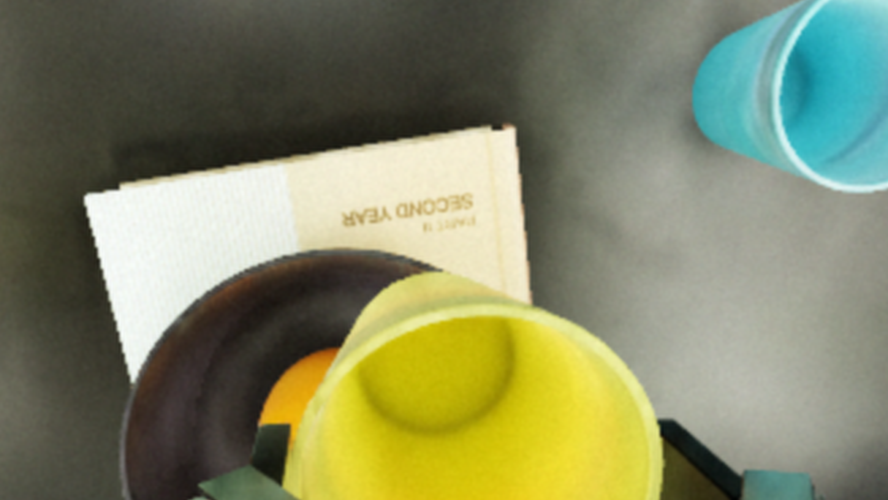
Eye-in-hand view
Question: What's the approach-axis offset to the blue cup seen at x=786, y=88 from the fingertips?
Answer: 193mm

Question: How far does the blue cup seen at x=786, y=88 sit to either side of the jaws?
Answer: 185mm to the right

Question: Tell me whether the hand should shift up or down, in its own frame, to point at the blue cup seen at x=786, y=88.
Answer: up

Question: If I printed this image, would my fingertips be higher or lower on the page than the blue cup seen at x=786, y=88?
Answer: lower

